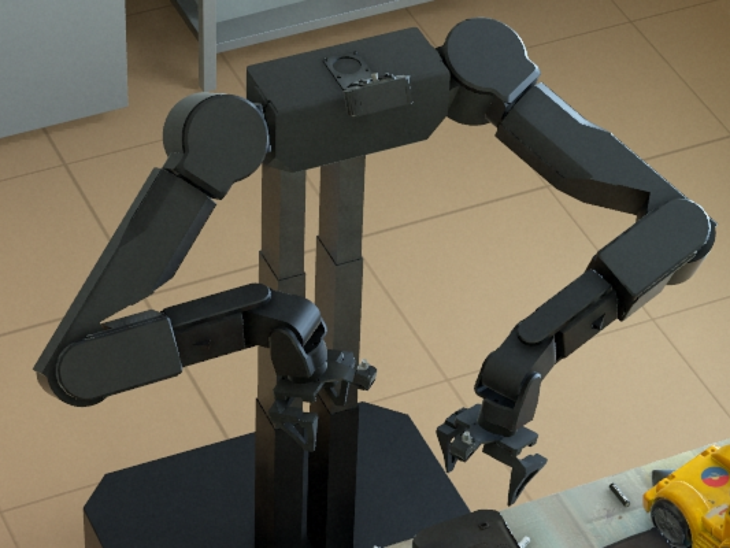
**Question:** how far away is pixel (592, 166) from the camera in this shot
Use feet. Number only.
**Answer:** 12.4

**Question:** farther from camera: pixel (78, 318) or pixel (311, 515)?
**Answer:** pixel (311, 515)

**Question:** Guess how far pixel (622, 541) is from the lens. Use feet. Number only.
**Answer:** 12.4

